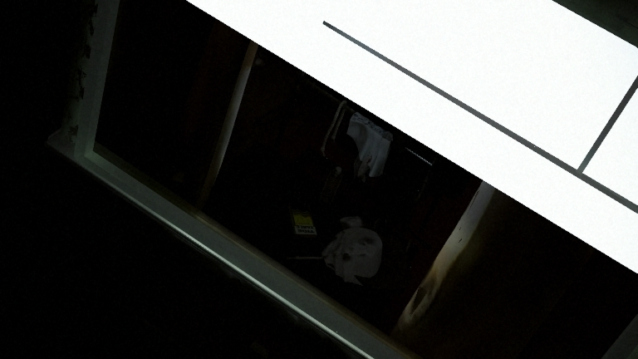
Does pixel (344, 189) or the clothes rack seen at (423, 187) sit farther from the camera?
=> pixel (344, 189)
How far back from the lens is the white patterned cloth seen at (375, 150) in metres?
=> 4.1
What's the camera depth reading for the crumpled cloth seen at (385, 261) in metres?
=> 4.0
